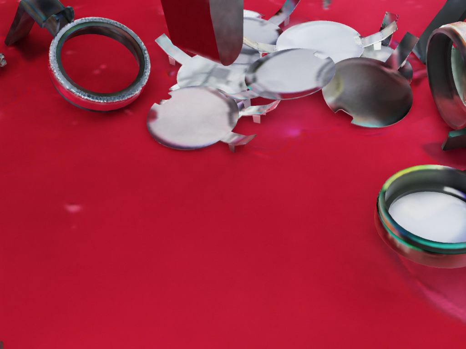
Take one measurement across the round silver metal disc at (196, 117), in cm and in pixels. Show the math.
Real size: about 6.1 cm
Opposite edges: (147, 115), (237, 120)
Size in the image = sqrt((237 - 147)^2 + (120 - 115)^2) = 90 px
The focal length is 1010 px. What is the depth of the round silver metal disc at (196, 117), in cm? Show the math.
Depth = focal length * real size / size in the image = 1010 * 6.1 / 90 = 68.5 cm
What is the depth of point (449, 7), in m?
0.693
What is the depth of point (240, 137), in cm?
63.8
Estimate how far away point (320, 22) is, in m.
0.725
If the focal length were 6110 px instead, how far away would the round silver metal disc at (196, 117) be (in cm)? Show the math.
Depth = focal length * real size / size in the image = 6110 * 6.1 / 90 = 414.1 cm
